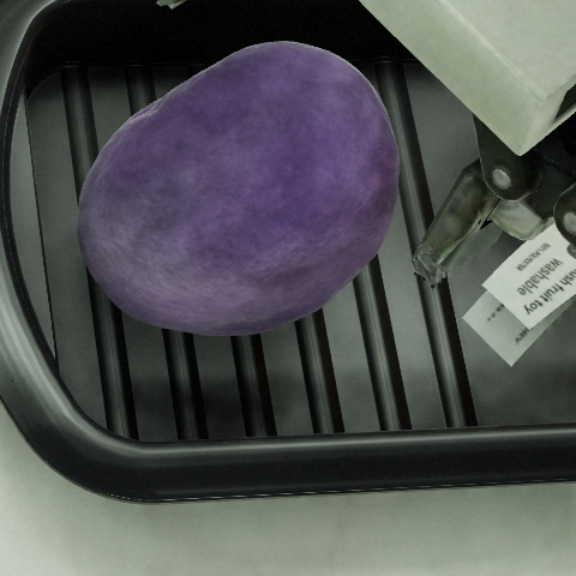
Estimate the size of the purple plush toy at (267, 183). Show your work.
True size ≈ 8.0 cm
Edges: (103, 292), (385, 107)
Size in the image = sqrt((385 - 103)^2 + (292 - 107)^2) = 337 px
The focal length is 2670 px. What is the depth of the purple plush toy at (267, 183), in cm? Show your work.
Depth = focal length * true size / size in the image = 2670 * 8.0 / 337 = 63.4 cm
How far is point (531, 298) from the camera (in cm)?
63.2
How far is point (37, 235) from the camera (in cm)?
65.1
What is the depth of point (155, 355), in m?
0.665
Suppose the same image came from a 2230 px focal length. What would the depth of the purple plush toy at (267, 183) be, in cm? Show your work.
Depth = focal length * true size / size in the image = 2230 * 8.0 / 337 = 52.9 cm
